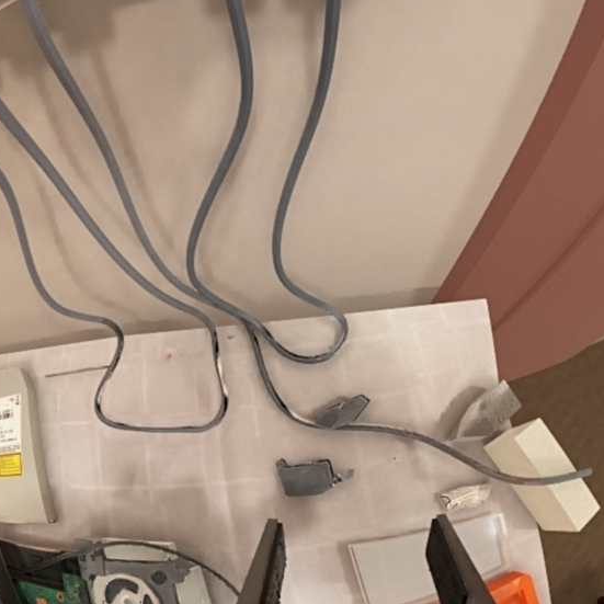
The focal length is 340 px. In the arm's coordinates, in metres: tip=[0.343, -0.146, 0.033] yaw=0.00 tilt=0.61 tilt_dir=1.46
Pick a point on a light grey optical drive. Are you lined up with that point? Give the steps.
Light grey optical drive: at (2, 443)
Going straight down, the gripper lands at: (340, 523)
Offset right in the picture ~ -0.263 m
Offset up in the picture ~ 0.012 m
Picture right, in the arm's axes = (cos(yaw), sin(yaw)) = (cos(0.00), sin(0.00)) = (1.000, 0.000)
Picture up, in the arm's axes = (-sin(yaw), cos(yaw)) = (0.000, 1.000)
Move = offset right * picture right + offset up * picture up = -0.263 * (1.000, 0.000) + 0.012 * (0.000, 1.000) = (-0.263, 0.012) m
New position = tip + move = (0.343, -0.146) + (-0.263, 0.012) = (0.080, -0.134) m
Length of the move = sqrt((-0.263)**2 + 0.012**2) = 0.263 m
Lined up (within 0.02 m)? 0.263 >= 0.02, so no
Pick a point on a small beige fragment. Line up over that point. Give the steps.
Small beige fragment: at (462, 498)
Going straight down, the gripper lands at: (340, 523)
Offset right in the picture ~ 0.079 m
Offset up in the picture ~ 0.011 m
Picture right, in the arm's axes = (cos(yaw), sin(yaw)) = (cos(0.00), sin(0.00)) = (1.000, 0.000)
Picture up, in the arm's axes = (-sin(yaw), cos(yaw)) = (0.000, 1.000)
Move = offset right * picture right + offset up * picture up = 0.079 * (1.000, 0.000) + 0.011 * (0.000, 1.000) = (0.079, 0.011) m
New position = tip + move = (0.343, -0.146) + (0.079, 0.011) = (0.422, -0.135) m
Length of the move = sqrt(0.079**2 + 0.011**2) = 0.080 m
Lined up before moving (within 0.02 m)? 0.080 >= 0.02, so no
